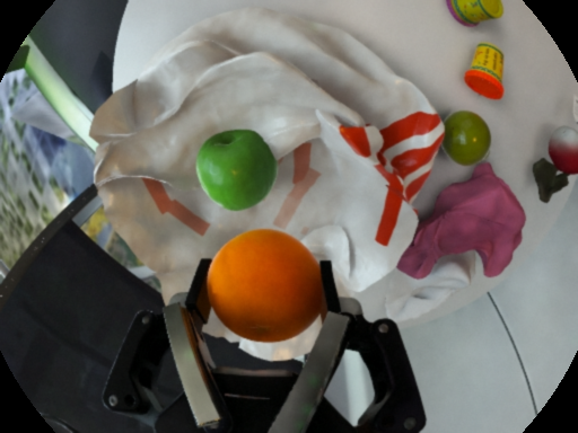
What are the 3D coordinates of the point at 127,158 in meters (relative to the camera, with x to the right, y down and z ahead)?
(-0.163, -0.059, 0.174)

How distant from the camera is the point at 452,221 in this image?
9.85 inches

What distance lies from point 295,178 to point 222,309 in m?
0.176

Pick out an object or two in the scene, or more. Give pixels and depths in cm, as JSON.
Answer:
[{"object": "yellow tub", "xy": [485, 65], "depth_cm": 12.5}, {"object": "orange fruit", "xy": [248, 280], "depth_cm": 10.3}, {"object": "green apple", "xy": [247, 164], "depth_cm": 17.0}]

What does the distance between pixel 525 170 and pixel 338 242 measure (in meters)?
0.385

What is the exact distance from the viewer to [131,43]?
0.492 feet

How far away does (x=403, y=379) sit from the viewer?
0.065m

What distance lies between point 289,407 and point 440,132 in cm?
22.4

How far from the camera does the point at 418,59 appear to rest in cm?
16.5

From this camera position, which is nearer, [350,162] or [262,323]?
[262,323]

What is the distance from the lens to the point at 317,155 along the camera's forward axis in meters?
0.220

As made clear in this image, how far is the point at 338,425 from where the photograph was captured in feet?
0.181

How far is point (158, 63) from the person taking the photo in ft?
0.357

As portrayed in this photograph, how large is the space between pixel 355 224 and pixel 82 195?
109.7 centimetres

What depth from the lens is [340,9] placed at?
143mm

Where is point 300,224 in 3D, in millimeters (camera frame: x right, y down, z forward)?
(16, 11, 291)

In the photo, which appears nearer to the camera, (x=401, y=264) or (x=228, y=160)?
(x=228, y=160)
